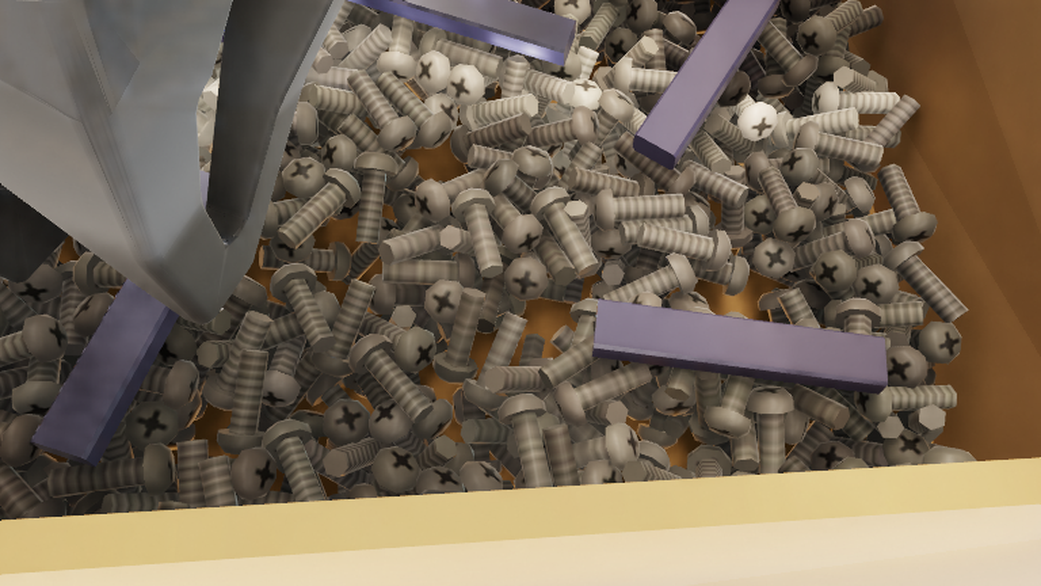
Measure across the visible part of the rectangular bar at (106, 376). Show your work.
True size ≈ 1.0 cm
Opposite edges: (77, 359), (135, 394)
Apparent size = sqrt((135 - 77)^2 + (394 - 359)^2) = 68 px
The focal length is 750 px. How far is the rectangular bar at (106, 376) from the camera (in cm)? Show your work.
Distance from the camera = focal length * true size / apparent size = 750 * 1.0 / 68 = 11.0 cm
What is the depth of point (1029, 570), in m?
0.077
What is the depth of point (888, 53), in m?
0.172
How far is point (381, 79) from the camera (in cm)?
15.0
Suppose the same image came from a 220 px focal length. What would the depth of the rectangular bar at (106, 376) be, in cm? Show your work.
Distance from the camera = focal length * true size / apparent size = 220 * 1.0 / 68 = 3.2 cm
